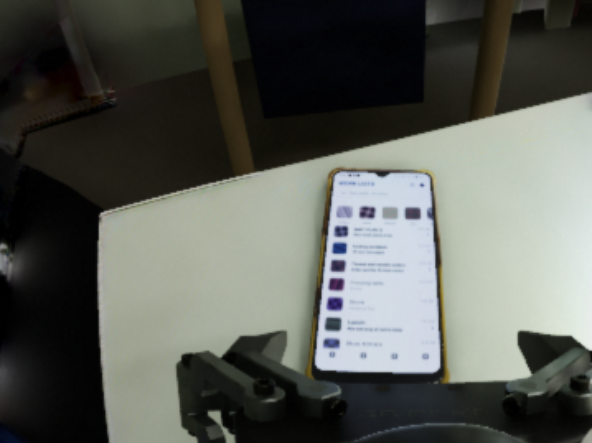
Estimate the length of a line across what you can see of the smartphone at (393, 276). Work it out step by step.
Real span ≈ 7.2 cm
Opposite edges: (319, 276), (438, 276)
Span in pixels = 438 - 319 = 119 px
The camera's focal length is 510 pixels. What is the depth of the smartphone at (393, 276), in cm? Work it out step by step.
Depth = focal length × real span / span in pixels = 510 × 7.2 / 119 = 30.9 cm
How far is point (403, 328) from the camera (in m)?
0.275
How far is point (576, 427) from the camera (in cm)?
10.0
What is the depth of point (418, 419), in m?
0.111
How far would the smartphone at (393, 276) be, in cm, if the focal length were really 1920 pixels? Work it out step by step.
Depth = focal length × real span / span in pixels = 1920 × 7.2 / 119 = 116.2 cm
